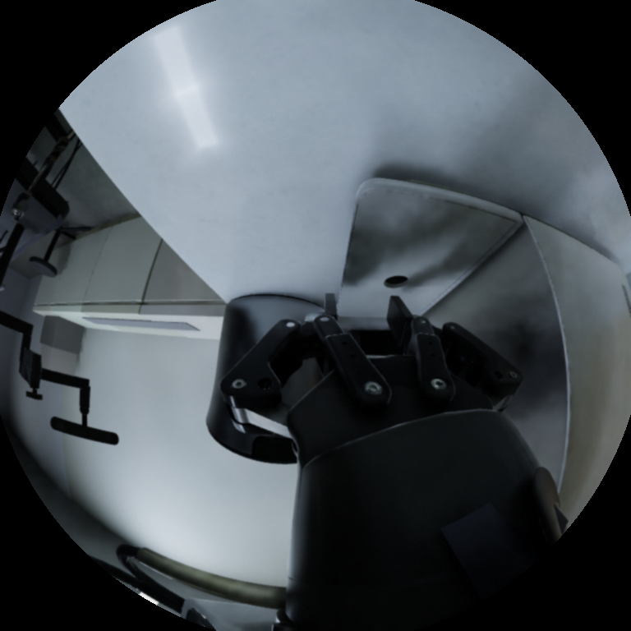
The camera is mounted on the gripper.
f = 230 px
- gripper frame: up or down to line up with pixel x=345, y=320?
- down
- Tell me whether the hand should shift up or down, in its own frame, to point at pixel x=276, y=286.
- down
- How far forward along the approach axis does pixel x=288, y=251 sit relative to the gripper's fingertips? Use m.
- 0.022 meters
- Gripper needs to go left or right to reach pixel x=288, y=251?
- left
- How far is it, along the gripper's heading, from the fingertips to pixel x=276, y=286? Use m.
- 0.069 meters
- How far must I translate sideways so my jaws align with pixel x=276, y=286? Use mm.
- left 76 millimeters
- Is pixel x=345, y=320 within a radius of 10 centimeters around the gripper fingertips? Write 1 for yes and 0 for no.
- 0
